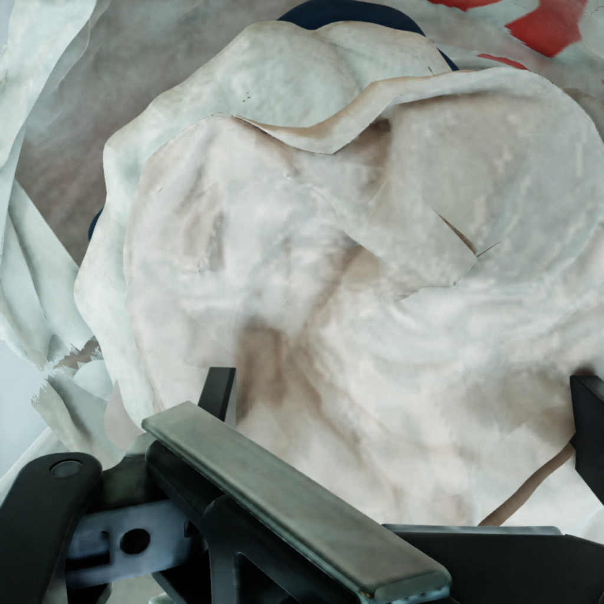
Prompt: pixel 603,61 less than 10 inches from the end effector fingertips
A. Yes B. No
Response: A. Yes

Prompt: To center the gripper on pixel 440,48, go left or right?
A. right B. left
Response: A. right

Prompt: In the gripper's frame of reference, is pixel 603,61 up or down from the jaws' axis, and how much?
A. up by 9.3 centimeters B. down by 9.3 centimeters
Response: A. up by 9.3 centimeters

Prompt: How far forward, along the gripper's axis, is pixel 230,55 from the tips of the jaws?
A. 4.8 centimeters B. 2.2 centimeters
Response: A. 4.8 centimeters

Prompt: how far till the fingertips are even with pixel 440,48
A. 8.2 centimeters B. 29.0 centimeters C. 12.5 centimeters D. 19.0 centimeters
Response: C. 12.5 centimeters

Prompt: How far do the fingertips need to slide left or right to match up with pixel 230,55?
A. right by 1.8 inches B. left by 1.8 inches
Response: B. left by 1.8 inches

